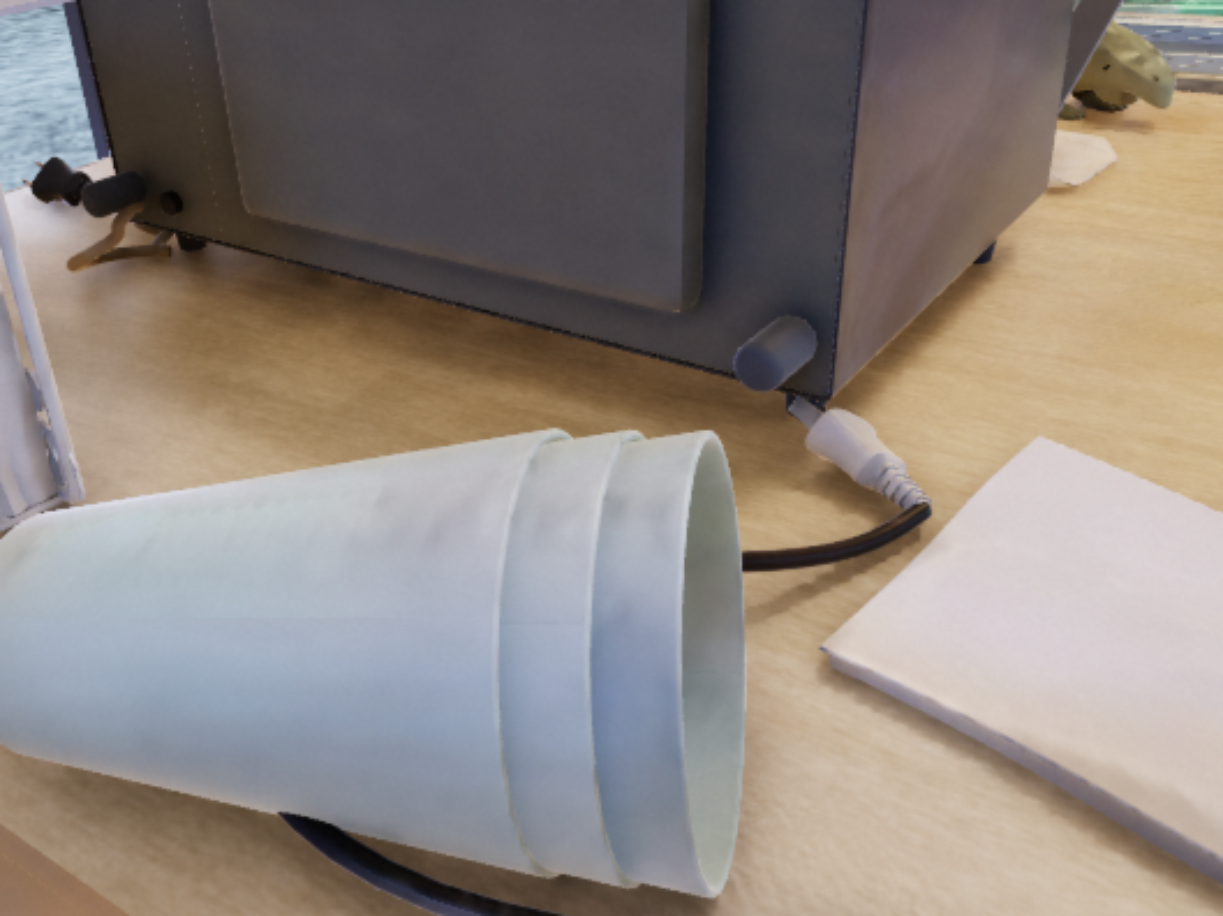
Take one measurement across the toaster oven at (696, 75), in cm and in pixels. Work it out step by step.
Actual size ≈ 46.9 cm
Edge pixels: (104, 123), (1097, 44)
Size in the image = √((1097 - 104)² + (123 - 44)²) = 996 px
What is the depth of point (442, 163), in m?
0.41
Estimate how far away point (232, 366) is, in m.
0.47
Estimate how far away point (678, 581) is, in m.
0.19
